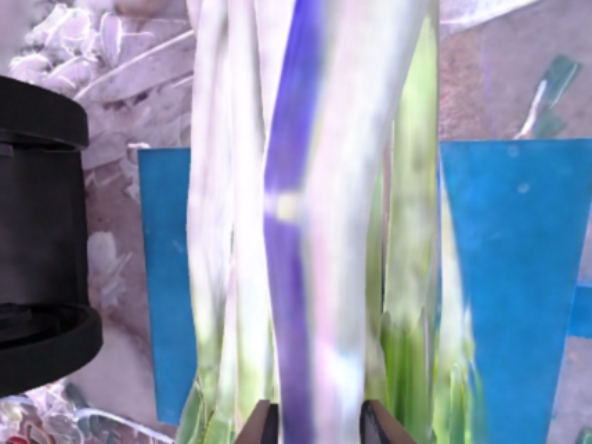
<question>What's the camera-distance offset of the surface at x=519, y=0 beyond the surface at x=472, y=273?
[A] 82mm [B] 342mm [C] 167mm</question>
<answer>[A] 82mm</answer>
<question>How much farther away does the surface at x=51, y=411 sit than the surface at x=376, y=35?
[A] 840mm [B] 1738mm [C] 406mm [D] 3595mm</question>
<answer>[C] 406mm</answer>
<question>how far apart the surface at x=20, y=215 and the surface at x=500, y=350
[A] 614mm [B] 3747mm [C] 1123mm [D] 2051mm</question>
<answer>[A] 614mm</answer>
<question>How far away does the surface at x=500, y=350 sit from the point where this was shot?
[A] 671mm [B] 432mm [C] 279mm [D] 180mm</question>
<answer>[C] 279mm</answer>
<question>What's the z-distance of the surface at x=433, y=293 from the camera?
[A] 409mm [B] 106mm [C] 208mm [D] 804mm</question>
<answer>[C] 208mm</answer>
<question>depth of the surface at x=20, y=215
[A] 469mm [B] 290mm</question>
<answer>[A] 469mm</answer>
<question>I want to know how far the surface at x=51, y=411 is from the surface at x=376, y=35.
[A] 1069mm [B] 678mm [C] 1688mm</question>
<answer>[B] 678mm</answer>
